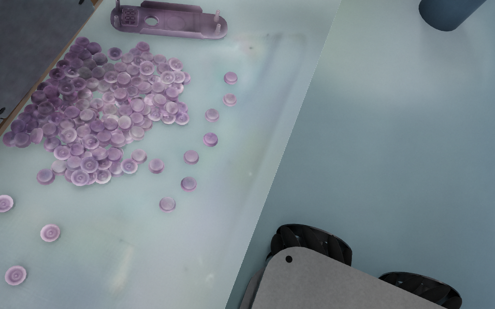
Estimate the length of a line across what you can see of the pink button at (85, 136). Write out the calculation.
Actual size ≈ 12.8 cm
Endpoints: (47, 184), (153, 54)
Apparent size = sqrt((153 - 47)^2 + (184 - 54)^2) = 168 px
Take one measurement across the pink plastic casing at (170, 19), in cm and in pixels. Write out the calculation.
Actual size ≈ 9.6 cm
Endpoints: (110, 14), (227, 24)
Apparent size = sqrt((227 - 110)^2 + (24 - 14)^2) = 117 px
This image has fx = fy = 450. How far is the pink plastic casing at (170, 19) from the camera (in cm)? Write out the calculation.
Distance from the camera = focal length * actual size / apparent size = 450 * 9.6 / 117 = 36.9 cm
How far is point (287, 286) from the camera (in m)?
0.758
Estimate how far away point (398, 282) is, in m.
1.018
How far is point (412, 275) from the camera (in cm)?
95.6
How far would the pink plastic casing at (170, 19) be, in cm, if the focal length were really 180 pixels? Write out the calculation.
Distance from the camera = focal length * actual size / apparent size = 180 * 9.6 / 117 = 14.8 cm
